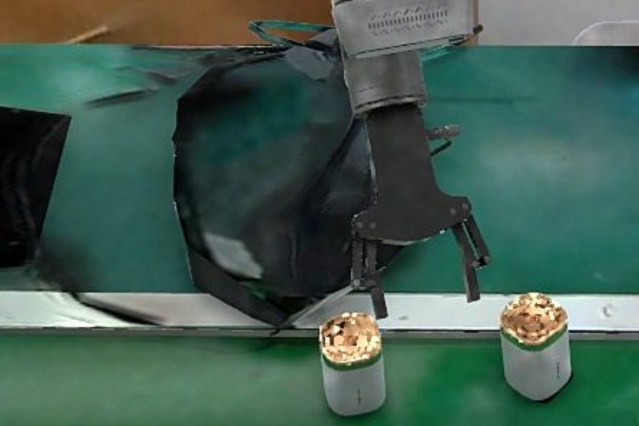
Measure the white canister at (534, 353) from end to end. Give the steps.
Physical span ≈ 9.0 cm
Opposite edges: (532, 292), (537, 399)
Span in the image = √((537 − 532)² + (399 − 292)²) = 107 px
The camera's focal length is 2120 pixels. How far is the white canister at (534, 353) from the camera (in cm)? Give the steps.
Distance from the camera = focal length × physical span / span in the image = 2120 × 9.0 / 107 = 178.3 cm
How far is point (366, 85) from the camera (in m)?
1.55
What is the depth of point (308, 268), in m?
1.80
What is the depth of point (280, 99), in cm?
186.4
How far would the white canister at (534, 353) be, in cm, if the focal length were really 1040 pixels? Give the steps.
Distance from the camera = focal length × physical span / span in the image = 1040 × 9.0 / 107 = 87.5 cm
